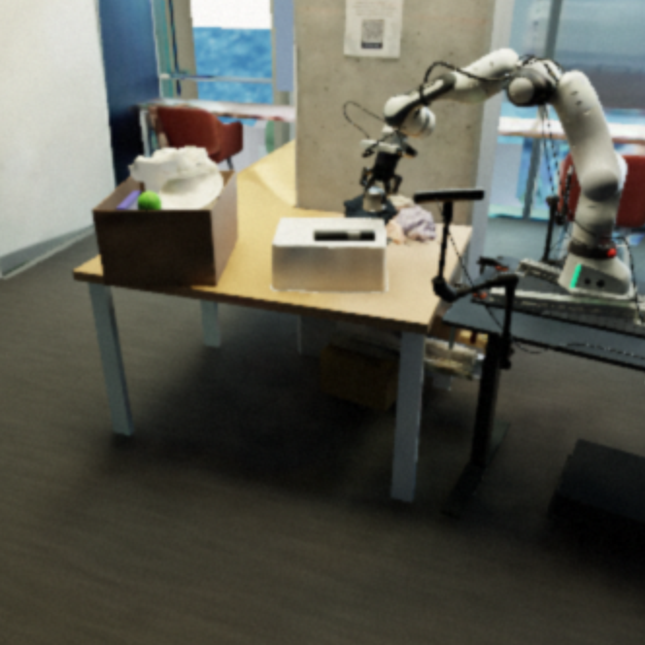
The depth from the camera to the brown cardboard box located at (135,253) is 7.3 ft.
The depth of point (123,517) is 7.7 ft.
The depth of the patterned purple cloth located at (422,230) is 8.6 ft.
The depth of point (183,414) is 9.5 ft.
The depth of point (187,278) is 7.4 ft.
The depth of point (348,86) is 9.0 ft.
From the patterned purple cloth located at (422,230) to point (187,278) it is 3.0 ft.
